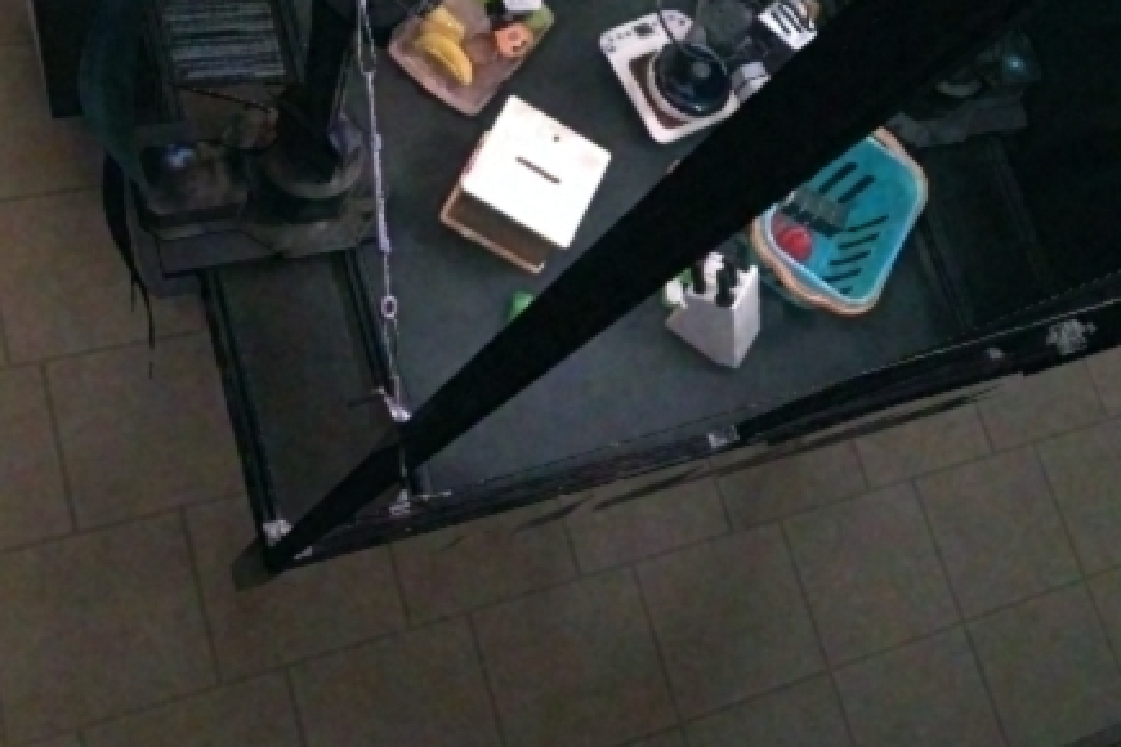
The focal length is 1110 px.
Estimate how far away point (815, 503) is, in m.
2.329
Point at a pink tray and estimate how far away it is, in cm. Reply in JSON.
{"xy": [439, 81], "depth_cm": 148.1}
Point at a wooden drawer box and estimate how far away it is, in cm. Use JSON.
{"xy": [516, 227], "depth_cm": 136.8}
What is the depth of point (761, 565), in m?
2.256
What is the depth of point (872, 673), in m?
2.258
